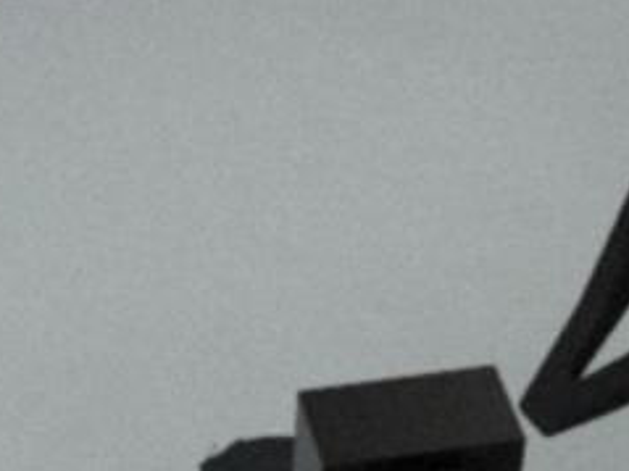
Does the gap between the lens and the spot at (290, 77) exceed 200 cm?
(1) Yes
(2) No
2
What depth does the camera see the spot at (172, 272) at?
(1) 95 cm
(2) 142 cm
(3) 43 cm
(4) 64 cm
1
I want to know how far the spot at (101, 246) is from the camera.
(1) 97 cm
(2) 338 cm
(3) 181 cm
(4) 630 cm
1
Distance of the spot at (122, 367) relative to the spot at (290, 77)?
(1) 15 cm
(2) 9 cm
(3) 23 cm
3
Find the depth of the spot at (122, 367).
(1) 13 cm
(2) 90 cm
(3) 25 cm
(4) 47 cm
2
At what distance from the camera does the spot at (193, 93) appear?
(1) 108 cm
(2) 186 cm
1
